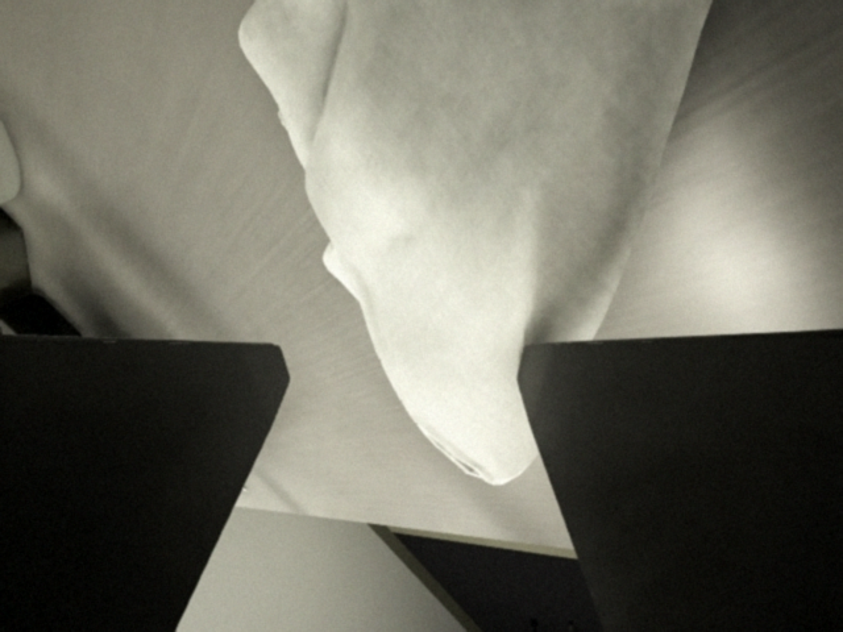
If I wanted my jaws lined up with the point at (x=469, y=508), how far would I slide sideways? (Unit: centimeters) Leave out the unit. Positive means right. 4.2
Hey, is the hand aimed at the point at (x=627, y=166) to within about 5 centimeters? no
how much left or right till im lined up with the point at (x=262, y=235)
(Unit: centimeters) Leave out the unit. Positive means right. -9.0
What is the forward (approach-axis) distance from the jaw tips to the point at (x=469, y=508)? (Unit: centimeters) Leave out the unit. 6.8
